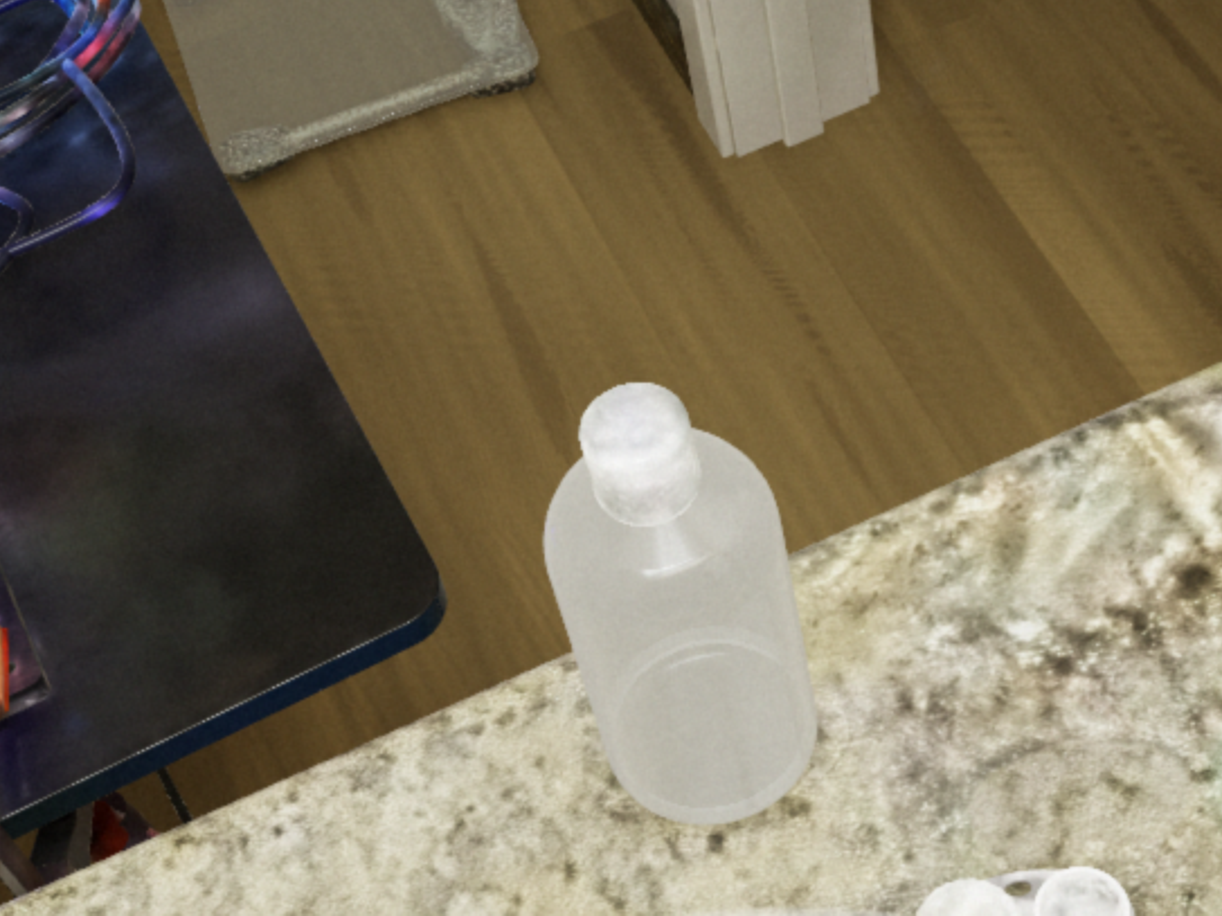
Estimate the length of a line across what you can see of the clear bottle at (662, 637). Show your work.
Actual span ≈ 6.4 cm
Endpoints: (576, 659), (796, 604)
Apparent span = √((796 - 576)² + (659 - 604)²) = 227 px
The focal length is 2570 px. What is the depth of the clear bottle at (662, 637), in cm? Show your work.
Distance = focal length × actual span / apparent span = 2570 × 6.4 / 227 = 72.5 cm
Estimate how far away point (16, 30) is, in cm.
123.1
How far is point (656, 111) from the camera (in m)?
2.170
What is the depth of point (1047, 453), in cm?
85.0
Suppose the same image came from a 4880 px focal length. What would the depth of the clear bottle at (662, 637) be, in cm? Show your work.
Distance = focal length × actual span / apparent span = 4880 × 6.4 / 227 = 137.6 cm
